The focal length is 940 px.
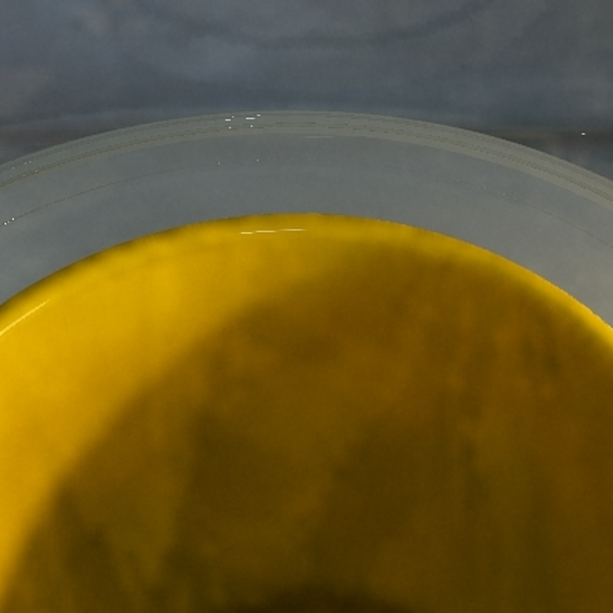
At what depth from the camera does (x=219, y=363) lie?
12.6 cm

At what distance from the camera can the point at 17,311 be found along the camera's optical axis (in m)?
0.103

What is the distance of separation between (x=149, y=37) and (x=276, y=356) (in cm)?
18.8

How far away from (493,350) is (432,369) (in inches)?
0.45

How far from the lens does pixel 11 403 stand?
0.107 meters

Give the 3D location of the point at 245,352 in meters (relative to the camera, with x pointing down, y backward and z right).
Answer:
(0.006, -0.126, -0.008)

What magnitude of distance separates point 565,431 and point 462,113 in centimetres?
20.9

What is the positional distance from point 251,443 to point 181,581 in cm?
3.3

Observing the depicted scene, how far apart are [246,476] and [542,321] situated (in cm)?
6.0

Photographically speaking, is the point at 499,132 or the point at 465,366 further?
the point at 499,132

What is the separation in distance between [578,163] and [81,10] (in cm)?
15.8

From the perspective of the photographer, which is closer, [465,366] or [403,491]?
[465,366]

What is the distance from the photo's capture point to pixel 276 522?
155mm

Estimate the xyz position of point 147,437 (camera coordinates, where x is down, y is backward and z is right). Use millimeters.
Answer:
(18, -129, -22)

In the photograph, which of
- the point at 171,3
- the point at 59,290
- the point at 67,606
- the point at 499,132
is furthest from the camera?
the point at 499,132

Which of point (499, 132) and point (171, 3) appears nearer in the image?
point (171, 3)

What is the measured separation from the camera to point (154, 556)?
0.146m

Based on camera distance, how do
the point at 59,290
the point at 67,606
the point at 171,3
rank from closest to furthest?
the point at 59,290, the point at 67,606, the point at 171,3

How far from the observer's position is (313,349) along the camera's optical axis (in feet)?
0.413

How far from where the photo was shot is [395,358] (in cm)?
12.4

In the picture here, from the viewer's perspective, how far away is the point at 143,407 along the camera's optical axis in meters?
0.125

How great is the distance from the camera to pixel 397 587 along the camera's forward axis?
0.536 feet

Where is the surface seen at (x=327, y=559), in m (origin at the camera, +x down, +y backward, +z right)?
(0.045, -0.163, 0.004)
